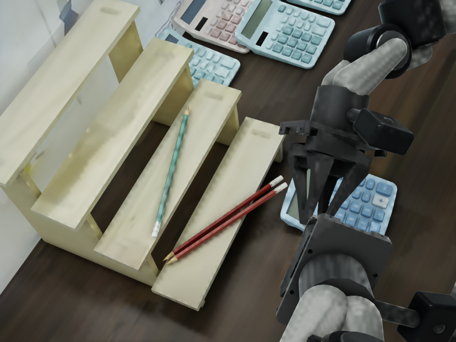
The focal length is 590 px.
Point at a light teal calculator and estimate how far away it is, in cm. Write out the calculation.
Pixel: (282, 25)
Opposite edges: (242, 18), (324, 46)
Size in the image = sqrt((324 - 242)^2 + (46 - 18)^2) = 87 px
Physical size: about 15.5 cm
Distance from the camera = focal length * physical size / size in the image = 590 * 15.5 / 87 = 105.1 cm
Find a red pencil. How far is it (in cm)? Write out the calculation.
Pixel: (205, 239)
Opposite edges: (165, 265), (286, 183)
Size in the image = sqrt((286 - 165)^2 + (265 - 183)^2) = 146 px
Physical size: about 20.4 cm
Distance from the camera = focal length * physical size / size in the image = 590 * 20.4 / 146 = 82.4 cm
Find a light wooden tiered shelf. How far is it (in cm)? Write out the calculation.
Pixel: (125, 250)
Opposite edges: (32, 77), (235, 236)
Size in the image = sqrt((235 - 32)^2 + (236 - 77)^2) = 258 px
Physical size: about 34.0 cm
Distance from the camera = focal length * physical size / size in the image = 590 * 34.0 / 258 = 77.8 cm
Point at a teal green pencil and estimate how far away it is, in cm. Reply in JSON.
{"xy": [172, 168], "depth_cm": 79.9}
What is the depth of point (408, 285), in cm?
81.2
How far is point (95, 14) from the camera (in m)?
0.806
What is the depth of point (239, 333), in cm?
80.1
